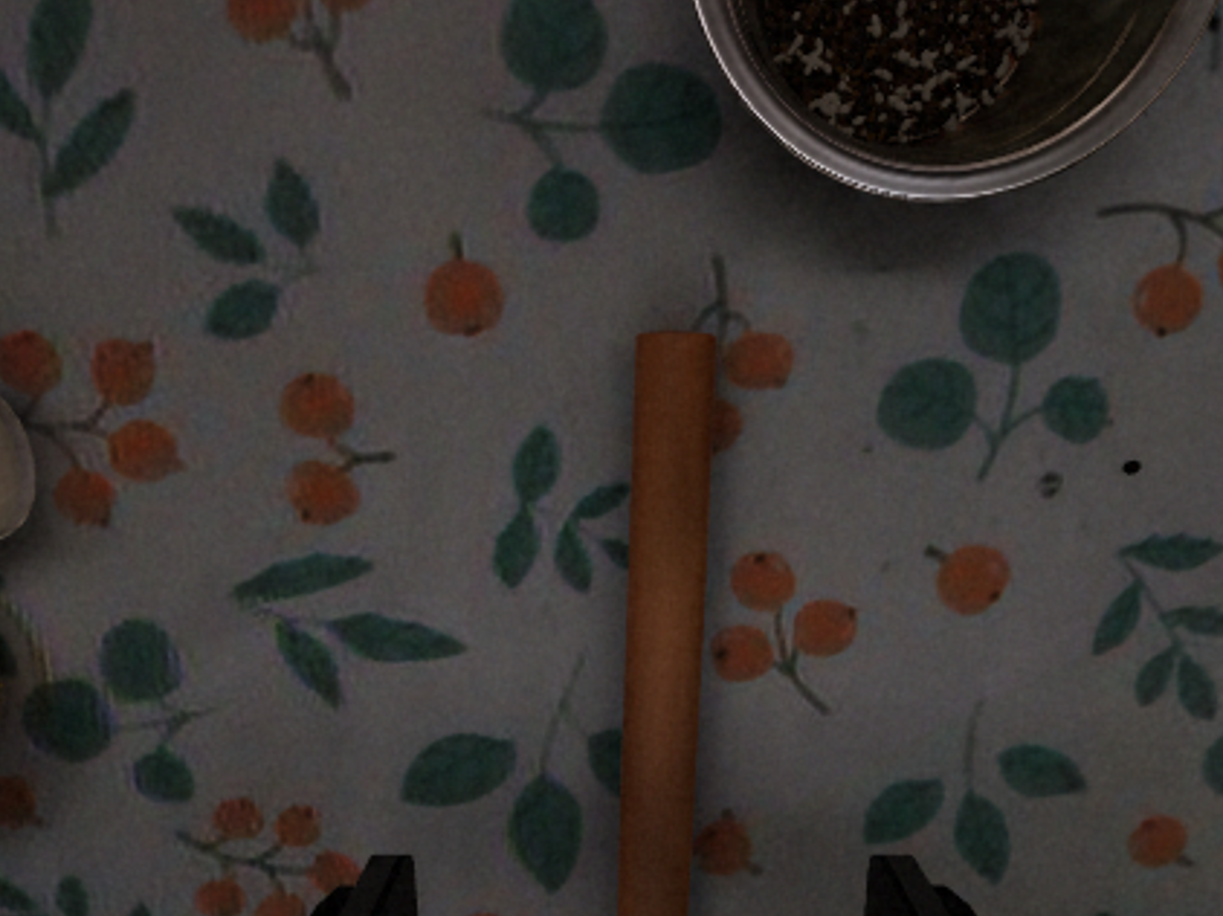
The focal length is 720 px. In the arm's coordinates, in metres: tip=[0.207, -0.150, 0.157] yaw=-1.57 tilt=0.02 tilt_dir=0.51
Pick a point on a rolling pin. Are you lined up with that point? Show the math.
Rolling pin: pixel (653, 847)
Spot straight below the gripper: (636, 683)
Error right in the image ~ 0.007 m
Error up in the image ~ -0.058 m
Image right, in the arm's axes = (cos(yaw), sin(yaw)) = (cos(-1.57), sin(-1.57)) = (0.001, -1.000)
Image up, in the arm's axes = (-sin(yaw), cos(yaw)) = (1.000, 0.001)
Move = error right * image right + error up * image up = 0.007 * (0.001, -1.000) + (-0.058) * (1.000, 0.001) = (-0.058, -0.007) m
Target = tip + move = (0.207, -0.150) + (-0.058, -0.007) = (0.149, -0.157) m
Distance to move = sqrt((-0.058)**2 + (-0.007)**2) = 0.058 m
Lined up (within 0.02 m)? 0.058 >= 0.02, so no
